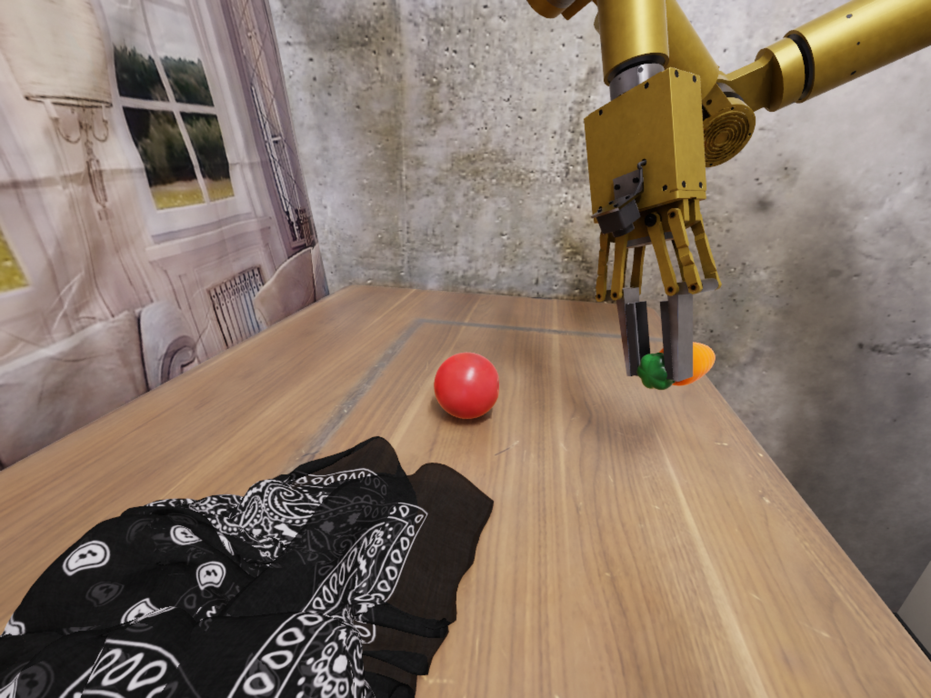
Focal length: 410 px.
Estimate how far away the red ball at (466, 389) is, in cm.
46.6
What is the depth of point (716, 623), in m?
0.267
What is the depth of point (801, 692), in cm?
23.2
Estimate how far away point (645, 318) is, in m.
0.376
